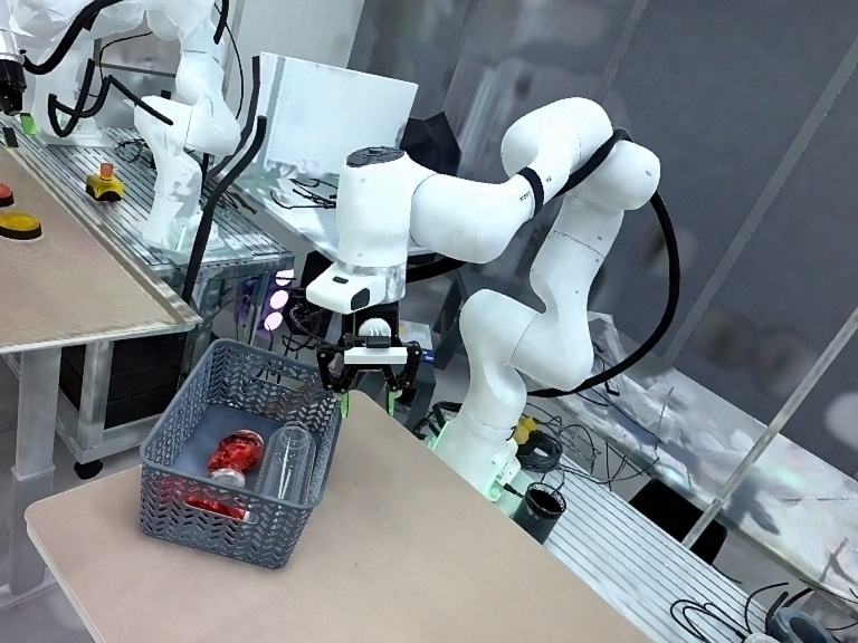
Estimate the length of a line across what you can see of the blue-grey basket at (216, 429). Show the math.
Physical size ≈ 22.9 cm
Edge pixels: (153, 428), (328, 475)
Size in the image = sqrt((328 - 153)^2 + (475 - 428)^2) = 181 px
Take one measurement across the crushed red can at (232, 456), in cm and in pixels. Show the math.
Physical size ≈ 6.3 cm
Edge pixels: (217, 448), (254, 467)
Size in the image = sqrt((254 - 217)^2 + (467 - 448)^2) = 42 px
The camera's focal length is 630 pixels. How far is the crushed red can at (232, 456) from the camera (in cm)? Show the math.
Depth = focal length * physical size / size in the image = 630 * 6.3 / 42 = 94.5 cm
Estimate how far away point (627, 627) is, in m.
0.94
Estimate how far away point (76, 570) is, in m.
0.73
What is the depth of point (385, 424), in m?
1.17
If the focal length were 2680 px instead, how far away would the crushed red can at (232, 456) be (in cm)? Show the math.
Depth = focal length * physical size / size in the image = 2680 * 6.3 / 42 = 402.0 cm
